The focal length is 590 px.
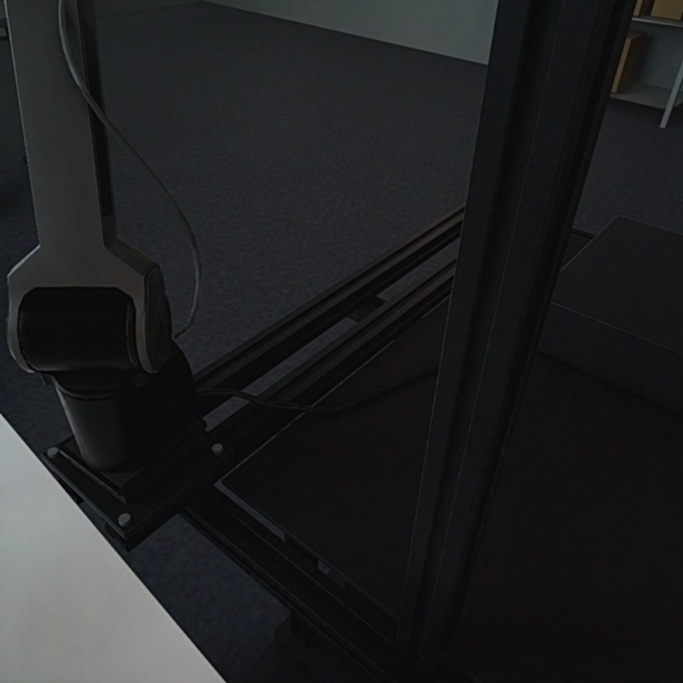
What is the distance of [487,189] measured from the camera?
0.203 meters

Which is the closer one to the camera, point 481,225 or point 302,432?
point 481,225

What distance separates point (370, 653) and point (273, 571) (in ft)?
0.320

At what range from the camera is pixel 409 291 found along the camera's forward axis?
73.6 cm

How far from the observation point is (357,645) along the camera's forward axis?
0.428 metres

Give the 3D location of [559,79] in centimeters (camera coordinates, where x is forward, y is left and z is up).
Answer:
(17.1, -6.3, 7.5)

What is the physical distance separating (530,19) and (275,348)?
1.665ft

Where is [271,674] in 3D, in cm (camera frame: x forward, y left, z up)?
(91.2, 10.7, -51.2)

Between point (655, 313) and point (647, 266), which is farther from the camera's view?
point (647, 266)

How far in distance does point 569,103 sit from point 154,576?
49.92 inches

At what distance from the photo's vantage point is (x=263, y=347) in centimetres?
64.4

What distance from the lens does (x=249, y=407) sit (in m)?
0.572

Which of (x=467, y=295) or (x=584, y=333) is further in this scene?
(x=584, y=333)

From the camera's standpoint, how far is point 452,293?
0.768 feet

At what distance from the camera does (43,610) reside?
421 millimetres

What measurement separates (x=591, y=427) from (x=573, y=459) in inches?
2.00

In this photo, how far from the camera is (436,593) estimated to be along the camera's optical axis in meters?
0.350

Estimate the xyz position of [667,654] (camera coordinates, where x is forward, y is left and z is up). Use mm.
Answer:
(421, -231, -222)

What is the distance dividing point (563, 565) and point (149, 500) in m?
0.336

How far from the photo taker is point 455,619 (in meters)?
0.392

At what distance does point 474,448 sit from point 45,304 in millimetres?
296

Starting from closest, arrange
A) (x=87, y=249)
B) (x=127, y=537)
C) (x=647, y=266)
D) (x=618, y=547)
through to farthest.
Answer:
(x=87, y=249) < (x=127, y=537) < (x=618, y=547) < (x=647, y=266)

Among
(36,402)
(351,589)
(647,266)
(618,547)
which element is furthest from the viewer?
(36,402)
